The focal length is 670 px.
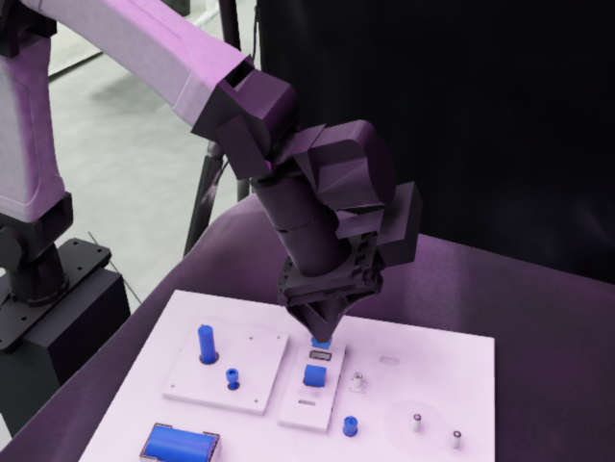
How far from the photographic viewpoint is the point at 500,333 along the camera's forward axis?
2.531 ft

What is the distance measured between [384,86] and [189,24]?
3.751 ft

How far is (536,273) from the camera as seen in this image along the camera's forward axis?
84.9cm

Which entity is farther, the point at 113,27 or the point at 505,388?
the point at 505,388

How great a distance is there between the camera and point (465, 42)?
140.6 centimetres

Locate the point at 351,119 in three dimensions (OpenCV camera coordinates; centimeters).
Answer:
(11.7, -29.6, 177.7)

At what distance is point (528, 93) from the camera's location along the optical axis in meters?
1.301

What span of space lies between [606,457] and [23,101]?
0.651m

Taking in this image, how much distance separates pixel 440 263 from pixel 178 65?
0.470 metres

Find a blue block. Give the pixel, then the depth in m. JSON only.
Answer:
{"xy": [315, 372], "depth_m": 0.681}

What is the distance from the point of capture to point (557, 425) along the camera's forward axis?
66.9 cm

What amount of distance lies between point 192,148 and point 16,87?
1.998 meters

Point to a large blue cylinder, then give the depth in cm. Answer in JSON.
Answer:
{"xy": [159, 438], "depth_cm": 61.2}

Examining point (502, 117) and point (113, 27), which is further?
point (502, 117)

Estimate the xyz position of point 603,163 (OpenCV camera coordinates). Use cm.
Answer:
(53.6, -12.2, 120.3)

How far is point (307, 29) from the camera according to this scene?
180.6cm

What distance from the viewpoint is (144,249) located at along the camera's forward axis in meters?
2.092

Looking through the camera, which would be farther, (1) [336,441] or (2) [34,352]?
(2) [34,352]

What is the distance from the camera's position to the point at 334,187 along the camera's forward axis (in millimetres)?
548
